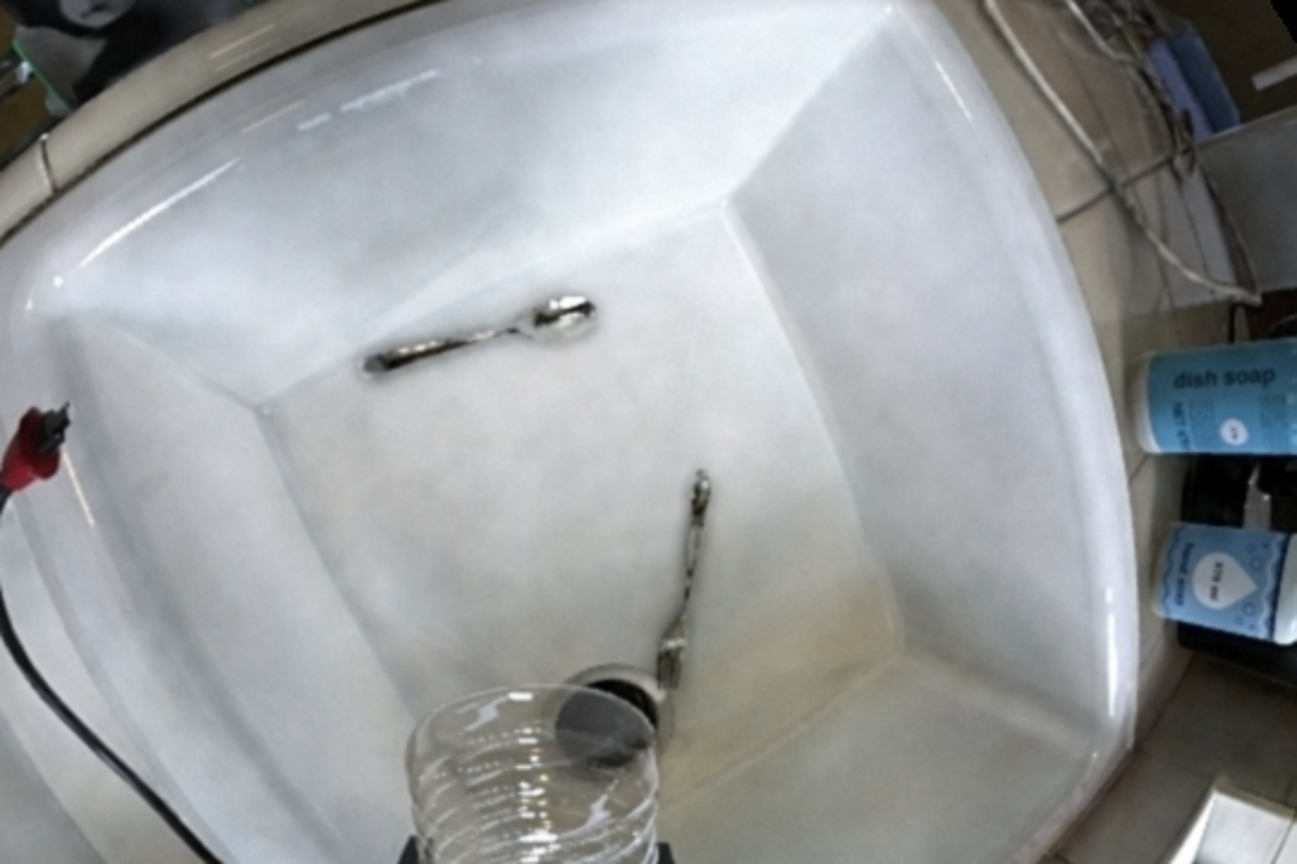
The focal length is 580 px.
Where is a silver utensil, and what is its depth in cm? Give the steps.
Pixel: (539, 324)
Edge pixels: (361, 359), (598, 312)
Size in the image = √((598 - 361)² + (359 - 312)²) = 242 px
Physical size ≈ 17.3 cm
Distance from the camera = focal length × physical size / size in the image = 580 × 17.3 / 242 = 41.5 cm
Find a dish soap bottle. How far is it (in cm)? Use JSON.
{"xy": [1212, 381], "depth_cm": 16.6}
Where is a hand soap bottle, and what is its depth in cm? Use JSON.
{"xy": [1195, 580], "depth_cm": 19.8}
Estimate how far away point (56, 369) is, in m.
0.142
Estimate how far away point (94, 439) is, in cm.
15.0
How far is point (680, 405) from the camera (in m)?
0.436
